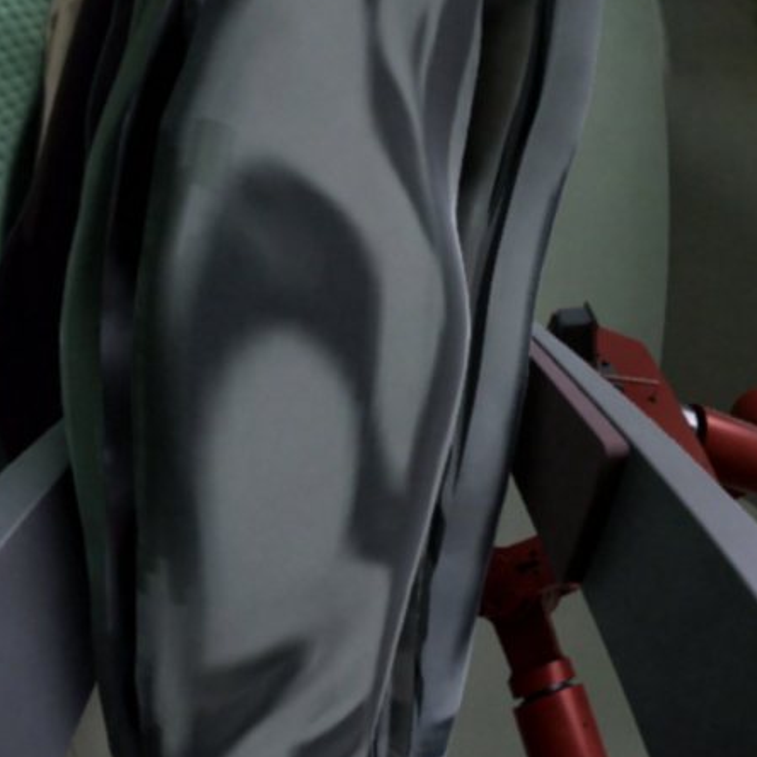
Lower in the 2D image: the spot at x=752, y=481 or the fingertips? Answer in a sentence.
The spot at x=752, y=481 is lower in the 2D image.

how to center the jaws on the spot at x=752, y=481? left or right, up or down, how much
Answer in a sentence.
Move 9 inches right and 5 inches down to align with the spot at x=752, y=481.

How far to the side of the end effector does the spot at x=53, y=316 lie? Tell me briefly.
Roughly 4 inches left.

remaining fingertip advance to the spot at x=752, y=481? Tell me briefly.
Something like 4 inches.

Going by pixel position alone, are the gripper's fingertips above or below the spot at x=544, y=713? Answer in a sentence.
The gripper's fingertips appear above the spot at x=544, y=713 in the image.

